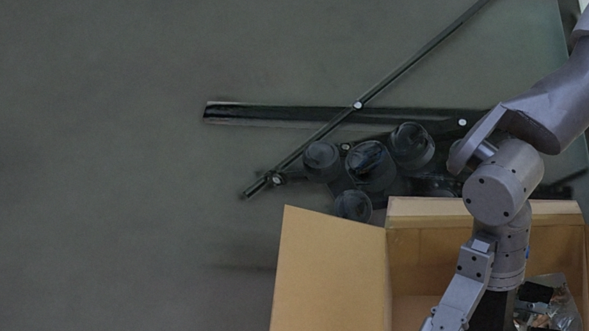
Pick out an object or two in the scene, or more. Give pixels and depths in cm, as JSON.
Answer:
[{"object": "small black block", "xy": [536, 291], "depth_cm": 204.9}, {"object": "black bar", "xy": [452, 121], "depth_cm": 227.8}, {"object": "dark grey caster", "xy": [319, 158], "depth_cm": 220.4}]

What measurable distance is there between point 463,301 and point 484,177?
0.126 meters

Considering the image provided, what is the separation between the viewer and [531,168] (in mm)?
1672

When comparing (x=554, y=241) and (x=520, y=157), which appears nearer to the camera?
(x=520, y=157)

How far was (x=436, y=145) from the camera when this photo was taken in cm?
224.2

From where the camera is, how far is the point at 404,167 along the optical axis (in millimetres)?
2221

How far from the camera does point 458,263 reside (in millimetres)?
1689

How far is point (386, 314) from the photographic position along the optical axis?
1990mm

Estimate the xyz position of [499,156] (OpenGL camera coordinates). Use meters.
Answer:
(0.198, 0.009, -1.668)

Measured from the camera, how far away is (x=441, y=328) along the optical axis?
166.0 centimetres

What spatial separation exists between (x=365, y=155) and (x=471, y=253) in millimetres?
528

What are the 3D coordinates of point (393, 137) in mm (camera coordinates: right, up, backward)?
(127, 35, -2220)

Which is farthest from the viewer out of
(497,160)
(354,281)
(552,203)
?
(552,203)

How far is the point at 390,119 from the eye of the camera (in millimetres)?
2295

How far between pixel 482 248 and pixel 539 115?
140mm

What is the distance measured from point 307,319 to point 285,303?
0.099 ft

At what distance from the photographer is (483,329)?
5.809ft

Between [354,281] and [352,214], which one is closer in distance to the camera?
[354,281]
